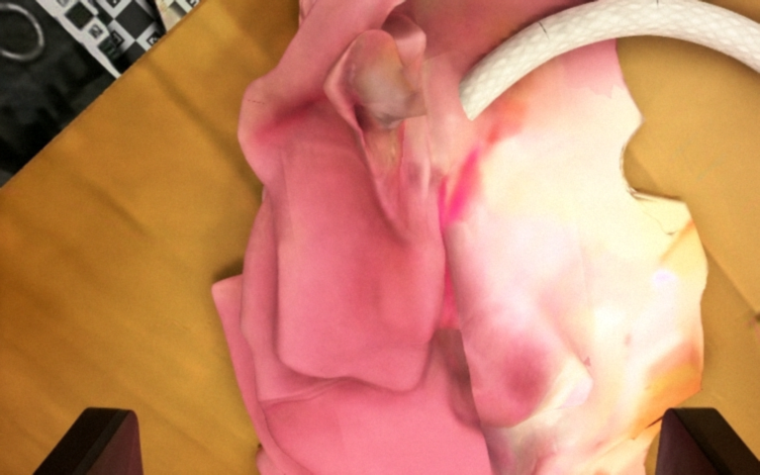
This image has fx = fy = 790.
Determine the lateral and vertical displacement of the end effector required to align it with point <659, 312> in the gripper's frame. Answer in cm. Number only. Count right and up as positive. 10.4, -4.4
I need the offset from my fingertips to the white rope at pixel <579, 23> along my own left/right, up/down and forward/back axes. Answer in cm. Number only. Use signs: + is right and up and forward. 6.2, 6.3, 14.1
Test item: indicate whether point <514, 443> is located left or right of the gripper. right
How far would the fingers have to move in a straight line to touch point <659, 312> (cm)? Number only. 19.0
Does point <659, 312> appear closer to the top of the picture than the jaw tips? yes
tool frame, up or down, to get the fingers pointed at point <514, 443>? down
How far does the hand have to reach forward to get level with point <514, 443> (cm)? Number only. 11.9
